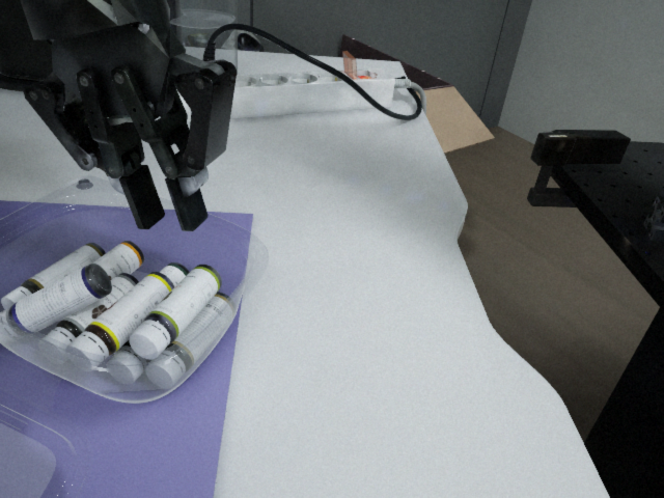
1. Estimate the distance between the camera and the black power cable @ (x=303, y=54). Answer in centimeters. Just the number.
64.5
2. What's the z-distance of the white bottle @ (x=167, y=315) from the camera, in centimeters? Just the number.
35.5
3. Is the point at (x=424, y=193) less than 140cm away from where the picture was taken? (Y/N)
Y
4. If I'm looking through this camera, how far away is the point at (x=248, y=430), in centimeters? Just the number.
35.0
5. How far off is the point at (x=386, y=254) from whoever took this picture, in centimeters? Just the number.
51.4
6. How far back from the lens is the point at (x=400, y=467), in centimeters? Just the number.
33.8
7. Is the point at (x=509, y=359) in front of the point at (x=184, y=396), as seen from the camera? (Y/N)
N
